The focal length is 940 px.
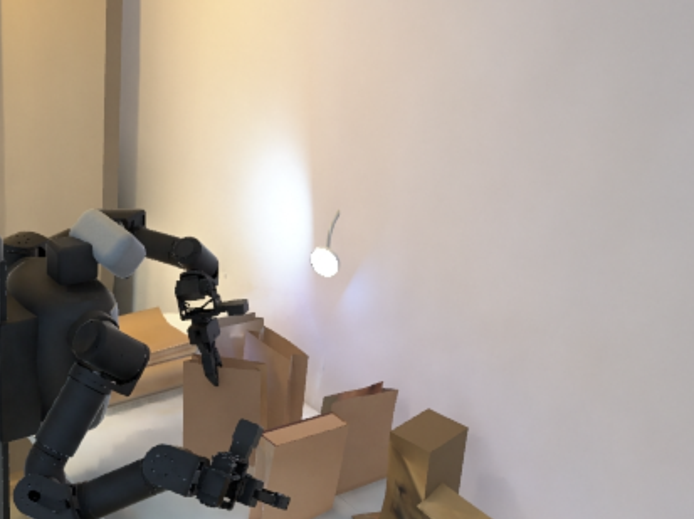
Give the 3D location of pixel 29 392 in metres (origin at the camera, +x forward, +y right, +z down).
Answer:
(1.951, -0.664, 0.278)

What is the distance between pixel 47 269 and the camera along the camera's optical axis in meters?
2.003

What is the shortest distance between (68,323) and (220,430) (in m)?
0.667

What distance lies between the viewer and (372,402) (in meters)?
2.443

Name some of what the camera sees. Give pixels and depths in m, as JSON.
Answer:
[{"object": "brown cardboard box", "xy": [432, 501], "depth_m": 2.185}]

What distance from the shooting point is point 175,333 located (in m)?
3.201

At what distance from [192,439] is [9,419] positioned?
613 mm

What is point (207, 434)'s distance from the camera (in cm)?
244.3

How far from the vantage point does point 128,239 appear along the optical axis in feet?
6.523

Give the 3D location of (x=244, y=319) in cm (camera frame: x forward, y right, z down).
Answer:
(279.4, -30.5, 18.0)

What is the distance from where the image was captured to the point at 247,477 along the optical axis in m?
1.851

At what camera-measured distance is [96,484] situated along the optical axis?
69.92 inches

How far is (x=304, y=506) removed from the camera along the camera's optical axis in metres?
2.314

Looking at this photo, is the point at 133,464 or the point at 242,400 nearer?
the point at 133,464

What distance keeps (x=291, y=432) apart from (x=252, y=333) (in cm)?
40.9

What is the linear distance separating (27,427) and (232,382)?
565 mm

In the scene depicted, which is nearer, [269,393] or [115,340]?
[115,340]

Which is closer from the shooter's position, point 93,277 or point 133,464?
point 133,464
